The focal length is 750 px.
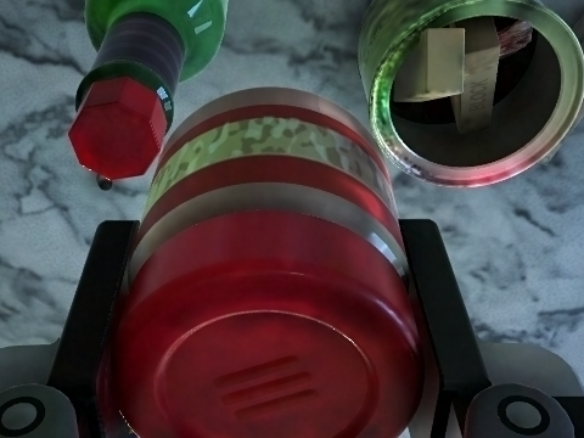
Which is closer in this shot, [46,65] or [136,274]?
[136,274]

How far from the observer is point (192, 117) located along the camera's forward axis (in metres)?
0.132

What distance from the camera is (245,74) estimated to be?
1.209 feet

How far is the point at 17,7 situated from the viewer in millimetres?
345

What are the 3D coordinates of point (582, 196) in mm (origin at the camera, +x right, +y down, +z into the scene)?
(159, -12, 416)

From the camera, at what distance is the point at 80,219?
0.416 meters

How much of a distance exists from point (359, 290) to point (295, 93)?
4.9 centimetres

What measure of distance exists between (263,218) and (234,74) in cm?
27.9

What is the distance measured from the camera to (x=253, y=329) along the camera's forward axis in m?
0.097

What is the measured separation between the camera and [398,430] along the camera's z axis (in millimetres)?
107

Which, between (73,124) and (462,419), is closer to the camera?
(462,419)

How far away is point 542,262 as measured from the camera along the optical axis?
44.2 centimetres

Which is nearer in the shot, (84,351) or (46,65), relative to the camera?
(84,351)

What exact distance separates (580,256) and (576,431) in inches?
14.71

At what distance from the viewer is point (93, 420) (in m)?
0.095

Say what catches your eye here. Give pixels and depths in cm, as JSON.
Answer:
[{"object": "wooden block", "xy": [447, 55], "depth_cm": 28.6}]

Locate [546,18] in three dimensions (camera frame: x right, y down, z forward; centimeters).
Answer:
(9.9, -7.8, 29.5)

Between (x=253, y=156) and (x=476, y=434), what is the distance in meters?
0.050
